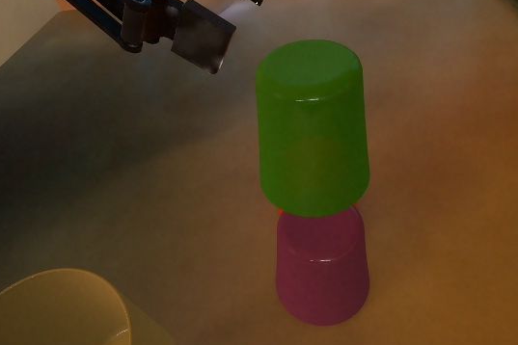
Operator: Compute the real length of the green plastic cup at (328, 106). Report lengths in cm. No need to be exact.
Robot: About 10 centimeters
Operator: Estimate, in the real 3D scene, the distance from the green plastic cup at (328, 106) to the purple plastic cup at (331, 260). Report lengths in cm. No need to be exact.
Robot: About 9 centimeters
Operator: how wide would u say the green plastic cup at (328, 106) is
Report lengths in cm. No need to be exact.
Robot: About 6 centimeters
Operator: How wide does the hand have to open to take the purple plastic cup at (331, 260)? Report lengths in cm. No need to be exact.
Robot: About 7 centimeters
